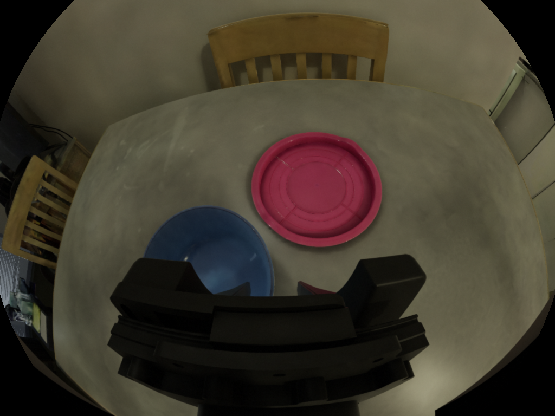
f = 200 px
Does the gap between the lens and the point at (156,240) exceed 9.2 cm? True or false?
true
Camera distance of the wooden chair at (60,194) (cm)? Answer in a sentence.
It's roughly 51.7 cm from the lens.
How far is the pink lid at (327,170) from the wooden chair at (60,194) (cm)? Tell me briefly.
About 107.1 cm, straight-line.
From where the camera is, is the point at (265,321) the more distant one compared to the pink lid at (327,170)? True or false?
false
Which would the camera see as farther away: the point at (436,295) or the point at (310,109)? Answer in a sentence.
It's the point at (310,109).
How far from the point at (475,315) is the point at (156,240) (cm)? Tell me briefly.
Looks like 44.1 cm.
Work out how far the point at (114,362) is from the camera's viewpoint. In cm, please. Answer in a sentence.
I'd say 18.5 cm.
